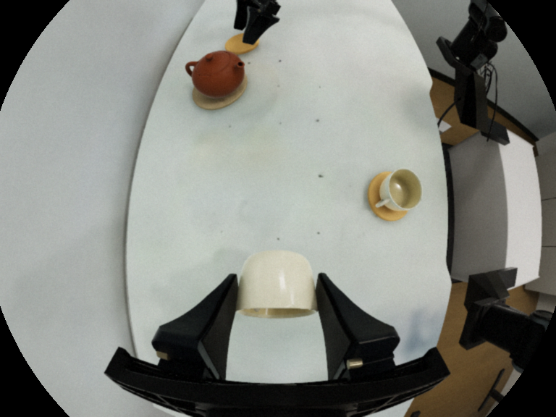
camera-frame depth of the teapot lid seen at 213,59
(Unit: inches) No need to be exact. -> 9in
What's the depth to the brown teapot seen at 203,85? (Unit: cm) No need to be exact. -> 25cm
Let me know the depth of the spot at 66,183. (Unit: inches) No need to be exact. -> 7in
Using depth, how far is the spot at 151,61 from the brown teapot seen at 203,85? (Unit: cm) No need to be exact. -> 20cm
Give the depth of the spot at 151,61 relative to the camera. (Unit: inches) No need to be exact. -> 11in
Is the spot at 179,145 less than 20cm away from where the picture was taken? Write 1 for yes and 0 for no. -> 0
